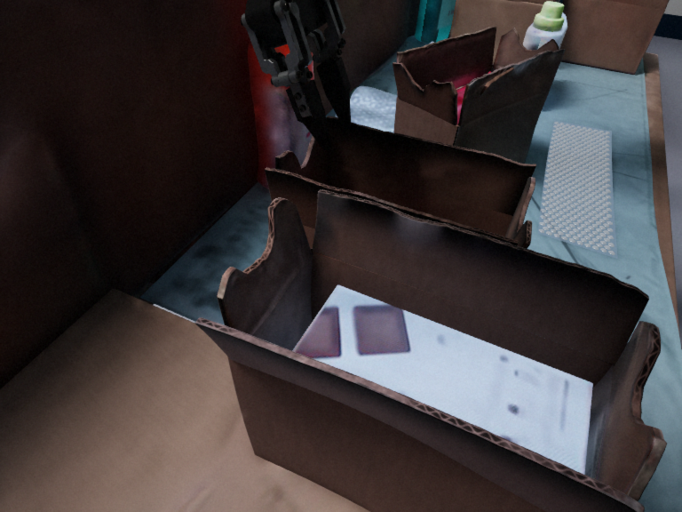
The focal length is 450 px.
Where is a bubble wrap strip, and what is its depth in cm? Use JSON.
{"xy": [587, 170], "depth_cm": 75.9}
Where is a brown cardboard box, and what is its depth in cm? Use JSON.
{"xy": [497, 102], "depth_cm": 59.2}
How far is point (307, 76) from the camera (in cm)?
35.1
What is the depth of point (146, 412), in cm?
39.2
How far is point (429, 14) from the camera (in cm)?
112.2
